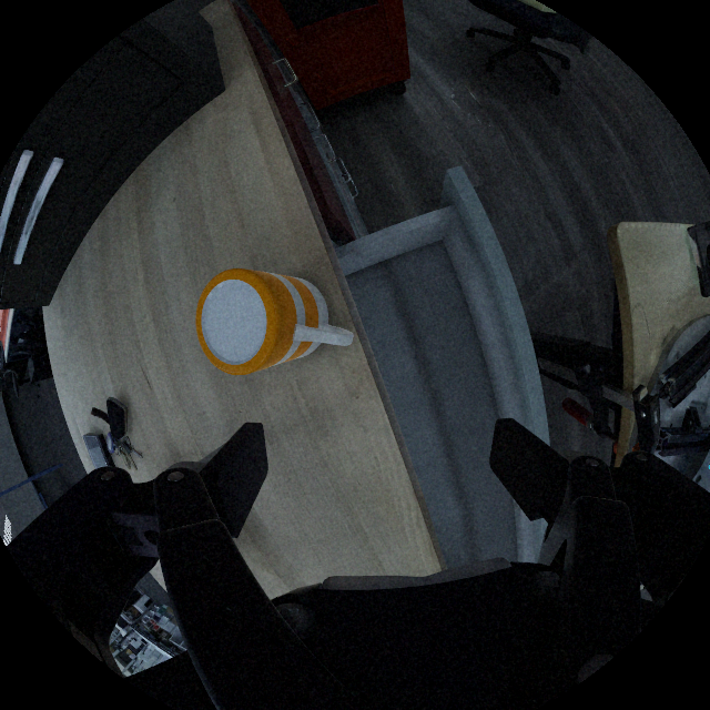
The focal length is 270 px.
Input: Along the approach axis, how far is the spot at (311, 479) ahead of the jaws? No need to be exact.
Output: Approx. 13 centimeters.
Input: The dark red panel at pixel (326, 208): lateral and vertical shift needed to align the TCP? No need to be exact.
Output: 4 centimeters left, then 16 centimeters up.
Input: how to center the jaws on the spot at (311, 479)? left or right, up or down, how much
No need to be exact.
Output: 5 centimeters left, then 11 centimeters down.
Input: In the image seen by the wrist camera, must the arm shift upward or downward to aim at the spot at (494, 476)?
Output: Down.
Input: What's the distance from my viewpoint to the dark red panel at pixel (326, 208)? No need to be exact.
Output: Approx. 25 centimeters.
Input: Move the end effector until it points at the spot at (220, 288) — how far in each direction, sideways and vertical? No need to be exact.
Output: 9 centimeters left, then 7 centimeters up.
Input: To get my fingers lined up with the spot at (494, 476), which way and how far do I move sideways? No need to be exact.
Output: 21 centimeters right.
